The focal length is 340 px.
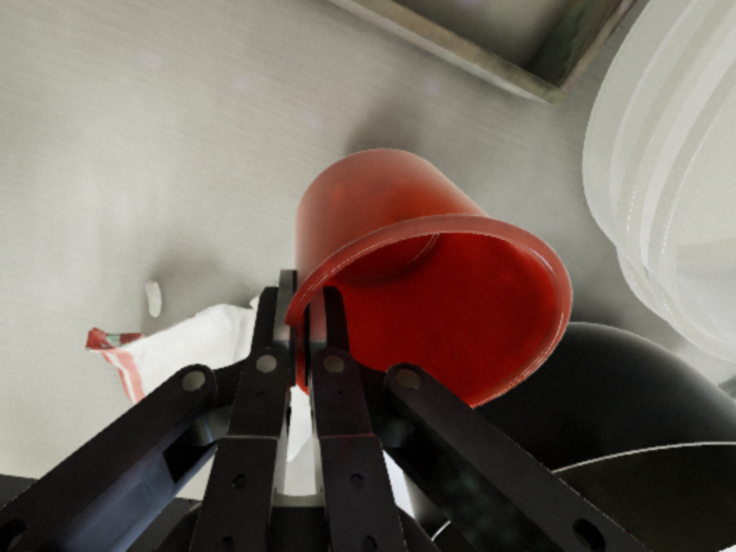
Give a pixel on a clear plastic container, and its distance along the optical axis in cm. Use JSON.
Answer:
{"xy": [678, 50], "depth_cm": 15.2}

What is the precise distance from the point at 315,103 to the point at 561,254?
202 millimetres

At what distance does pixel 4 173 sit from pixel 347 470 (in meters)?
0.237

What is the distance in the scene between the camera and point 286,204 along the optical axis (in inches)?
7.88

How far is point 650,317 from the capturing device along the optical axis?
0.332m

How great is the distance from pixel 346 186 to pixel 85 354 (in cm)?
26.7

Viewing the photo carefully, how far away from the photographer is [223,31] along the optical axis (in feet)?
0.455

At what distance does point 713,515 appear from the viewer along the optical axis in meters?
0.350

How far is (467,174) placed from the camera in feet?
0.706

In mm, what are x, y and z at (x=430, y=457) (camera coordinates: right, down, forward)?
(13, 45, 97)

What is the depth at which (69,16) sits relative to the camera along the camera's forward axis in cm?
11.9

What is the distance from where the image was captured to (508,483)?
76mm

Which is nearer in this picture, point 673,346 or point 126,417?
point 126,417

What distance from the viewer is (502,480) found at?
7.6cm

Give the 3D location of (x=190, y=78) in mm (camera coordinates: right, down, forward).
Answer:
(-91, -101, 147)

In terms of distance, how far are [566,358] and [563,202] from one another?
4.02 inches

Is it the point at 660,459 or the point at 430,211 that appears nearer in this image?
the point at 430,211

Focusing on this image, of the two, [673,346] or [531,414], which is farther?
[673,346]
